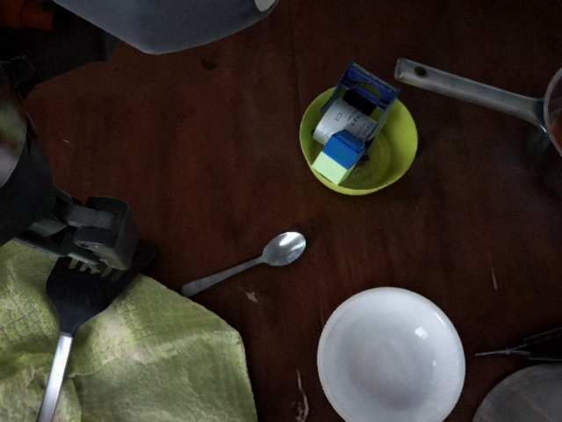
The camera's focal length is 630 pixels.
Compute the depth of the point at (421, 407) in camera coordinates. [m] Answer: roughly 0.587 metres
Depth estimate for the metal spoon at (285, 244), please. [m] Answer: roughly 0.642 metres
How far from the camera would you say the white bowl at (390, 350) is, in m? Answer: roughly 0.615 metres
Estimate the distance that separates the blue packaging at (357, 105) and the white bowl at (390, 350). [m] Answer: roughly 0.248 metres
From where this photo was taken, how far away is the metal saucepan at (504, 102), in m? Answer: roughly 0.613 metres
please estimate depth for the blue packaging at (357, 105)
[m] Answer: roughly 0.649 metres
